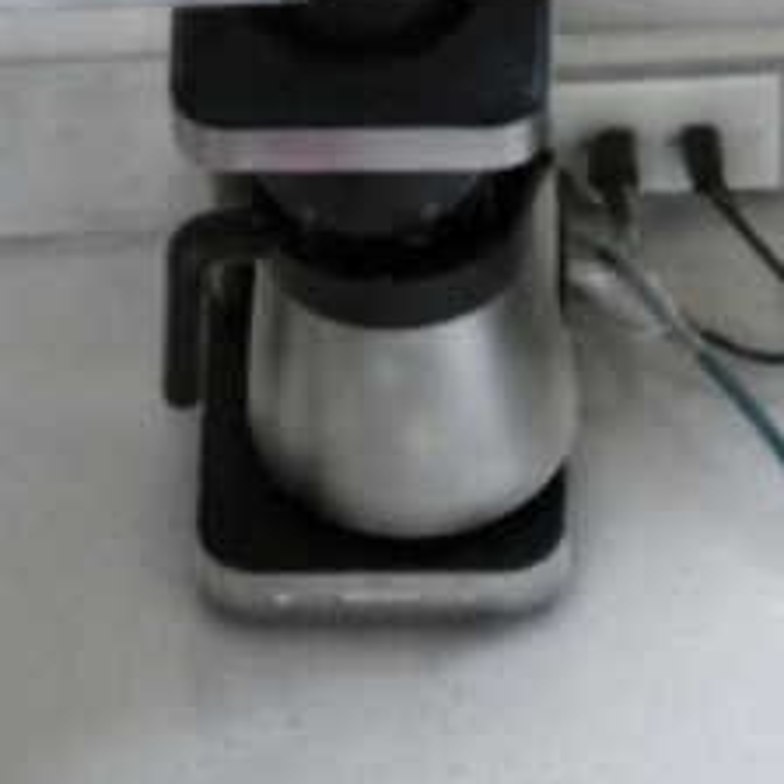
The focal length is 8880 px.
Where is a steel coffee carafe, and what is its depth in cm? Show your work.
Position in the image: (481, 432)
Edges: (161, 370), (566, 333)
Apparent size = √((566 − 161)² + (370 − 333)²) = 407 px
Actual size ≈ 19.0 cm
Distance = focal length × actual size ÷ apparent size = 8880 × 19.0 ÷ 407 = 414.5 cm
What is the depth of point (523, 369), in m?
4.14
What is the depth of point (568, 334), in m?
4.30
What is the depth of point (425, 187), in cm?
404.0
